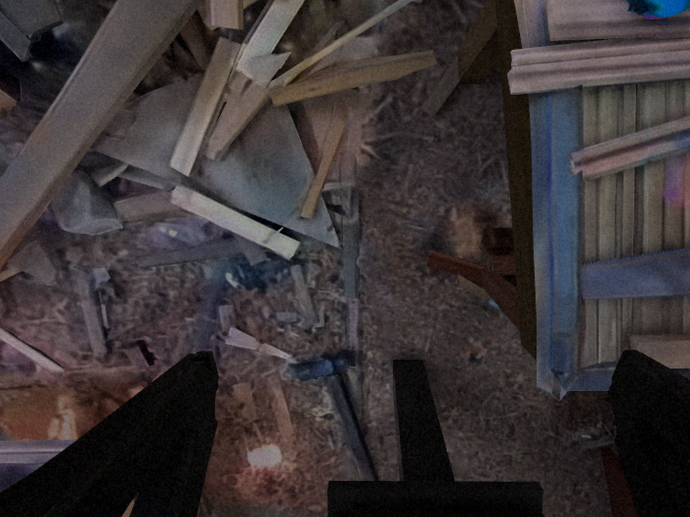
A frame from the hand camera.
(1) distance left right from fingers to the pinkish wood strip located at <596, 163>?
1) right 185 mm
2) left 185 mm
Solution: 1
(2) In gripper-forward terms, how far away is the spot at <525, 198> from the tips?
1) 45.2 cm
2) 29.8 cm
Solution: 2
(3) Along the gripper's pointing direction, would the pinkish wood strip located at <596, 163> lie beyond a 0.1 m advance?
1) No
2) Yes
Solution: 2
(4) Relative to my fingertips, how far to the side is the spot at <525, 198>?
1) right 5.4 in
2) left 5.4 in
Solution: 1
